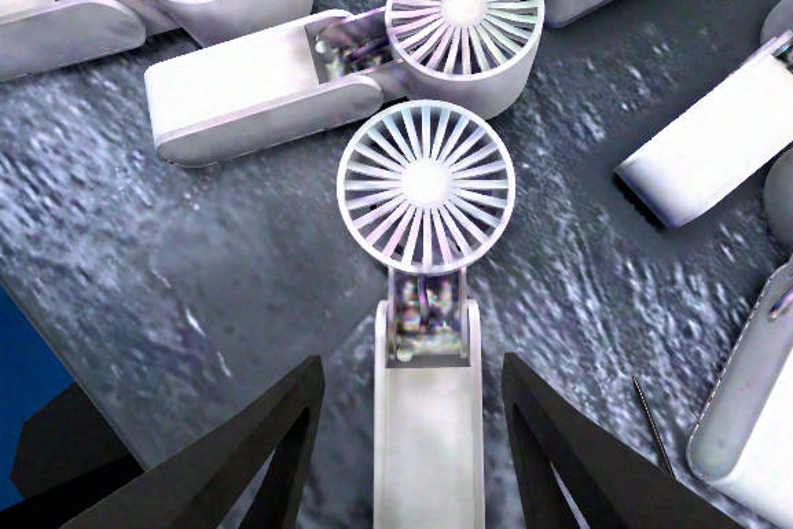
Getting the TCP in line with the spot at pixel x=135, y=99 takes 137 millimetres to the left and 73 millimetres up.
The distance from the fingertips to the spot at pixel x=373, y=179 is 79 millimetres.
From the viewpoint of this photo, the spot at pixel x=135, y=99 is 166 millimetres away.
